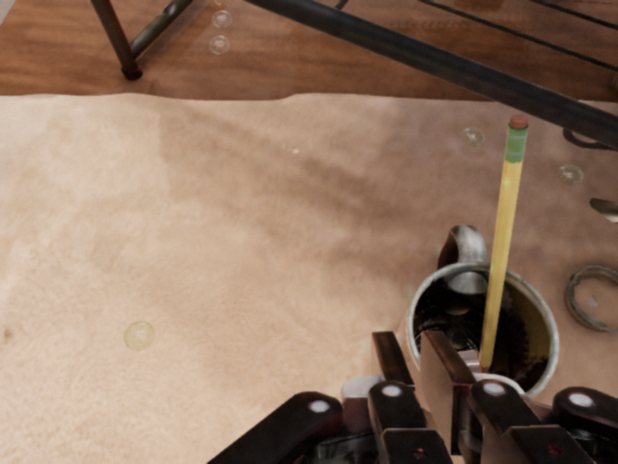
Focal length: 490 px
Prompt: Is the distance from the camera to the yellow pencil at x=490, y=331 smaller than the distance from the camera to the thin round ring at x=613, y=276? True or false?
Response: true

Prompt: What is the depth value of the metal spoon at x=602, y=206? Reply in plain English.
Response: 36.7 centimeters.

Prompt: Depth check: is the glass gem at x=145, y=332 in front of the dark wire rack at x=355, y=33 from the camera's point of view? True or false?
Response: false

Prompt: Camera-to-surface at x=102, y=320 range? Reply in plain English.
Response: I'd estimate 33.9 centimeters.

